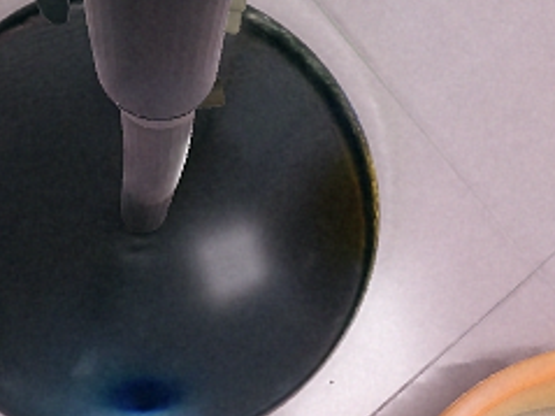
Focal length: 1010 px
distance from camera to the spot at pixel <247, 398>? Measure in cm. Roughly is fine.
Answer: ~83 cm.
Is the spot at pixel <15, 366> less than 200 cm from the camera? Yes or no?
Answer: Yes.
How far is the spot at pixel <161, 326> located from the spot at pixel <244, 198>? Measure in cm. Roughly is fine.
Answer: ~13 cm.
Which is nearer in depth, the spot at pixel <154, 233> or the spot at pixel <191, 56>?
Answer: The spot at pixel <191, 56>.
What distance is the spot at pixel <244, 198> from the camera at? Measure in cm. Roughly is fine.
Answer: ~84 cm.
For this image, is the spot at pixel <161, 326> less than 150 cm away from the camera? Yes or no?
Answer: Yes.
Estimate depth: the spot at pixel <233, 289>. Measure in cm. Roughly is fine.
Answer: ~83 cm.
